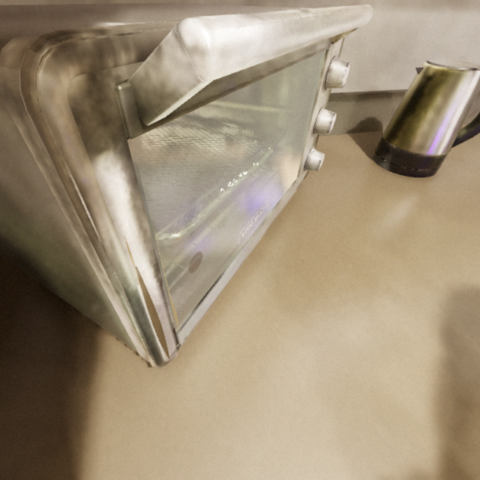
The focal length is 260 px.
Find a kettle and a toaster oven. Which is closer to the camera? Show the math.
Kettle: pixel (408, 129), depth ≈ 52.1 cm
Toaster oven: pixel (80, 124), depth ≈ 9.1 cm
Compare the depths: 9.1 < 52.1
Closer: toaster oven
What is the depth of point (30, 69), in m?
0.074
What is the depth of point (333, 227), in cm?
43.7
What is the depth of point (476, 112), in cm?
77.8
